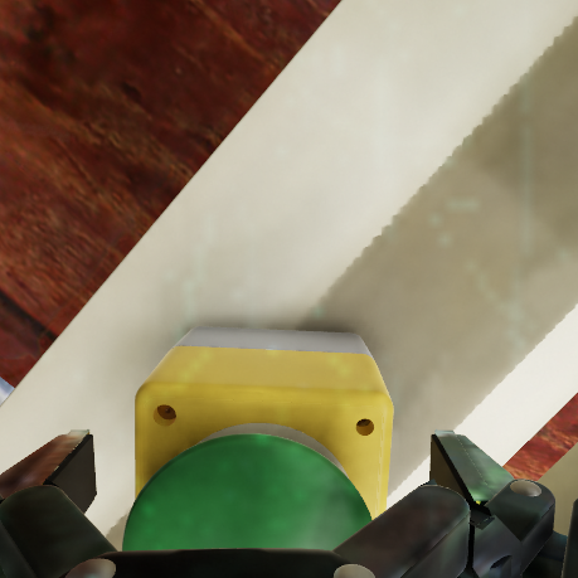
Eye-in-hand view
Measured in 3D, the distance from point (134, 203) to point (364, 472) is 378 mm.
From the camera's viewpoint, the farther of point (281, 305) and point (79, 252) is point (79, 252).
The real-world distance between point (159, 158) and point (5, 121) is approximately 132 mm.
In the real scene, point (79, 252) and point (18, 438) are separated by 283 mm, point to point.
